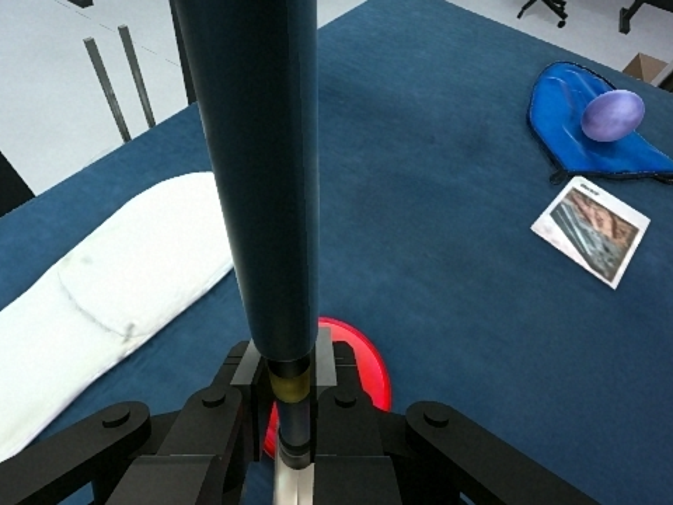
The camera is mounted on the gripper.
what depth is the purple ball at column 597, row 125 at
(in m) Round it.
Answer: Estimated at 0.44 m.
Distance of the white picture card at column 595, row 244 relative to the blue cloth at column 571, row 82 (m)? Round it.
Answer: The distance is about 0.36 m.
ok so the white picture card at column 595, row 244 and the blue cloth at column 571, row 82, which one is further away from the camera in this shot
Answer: That's the blue cloth.
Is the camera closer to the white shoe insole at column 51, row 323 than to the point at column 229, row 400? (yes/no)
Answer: No
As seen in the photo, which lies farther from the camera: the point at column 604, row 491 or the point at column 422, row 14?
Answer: That's the point at column 422, row 14.
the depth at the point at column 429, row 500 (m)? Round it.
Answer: 0.07 m.
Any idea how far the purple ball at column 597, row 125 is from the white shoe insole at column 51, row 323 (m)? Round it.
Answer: About 0.60 m.
